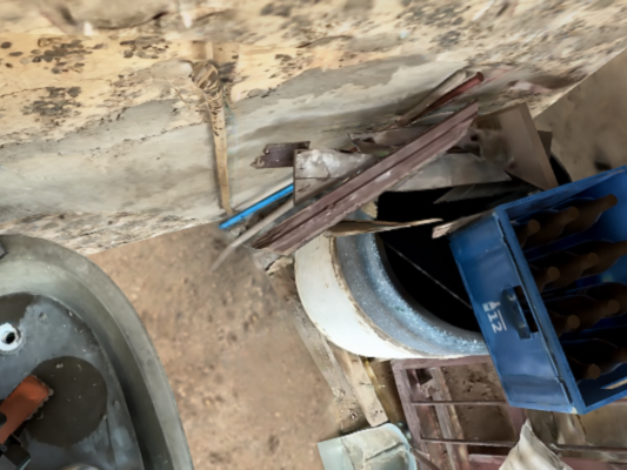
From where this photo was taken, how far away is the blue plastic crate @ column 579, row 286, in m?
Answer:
1.36
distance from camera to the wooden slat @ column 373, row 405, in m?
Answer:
2.03
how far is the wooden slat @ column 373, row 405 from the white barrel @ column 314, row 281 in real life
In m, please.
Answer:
0.55
